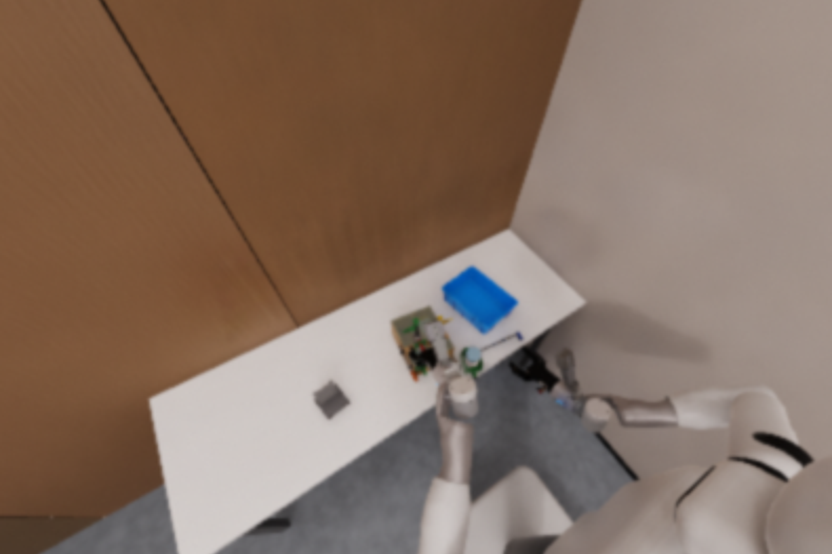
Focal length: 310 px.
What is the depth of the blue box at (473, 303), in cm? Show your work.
Physical size ~ 19.2 cm
Endpoints: (462, 318), (492, 280)
Apparent size = sqrt((492 - 462)**2 + (318 - 280)**2) = 48 px
Distance from the camera = focal length * physical size / apparent size = 310 * 19.2 / 48 = 124.0 cm
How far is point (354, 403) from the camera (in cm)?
98.8
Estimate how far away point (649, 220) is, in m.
0.920
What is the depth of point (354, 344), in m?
1.101
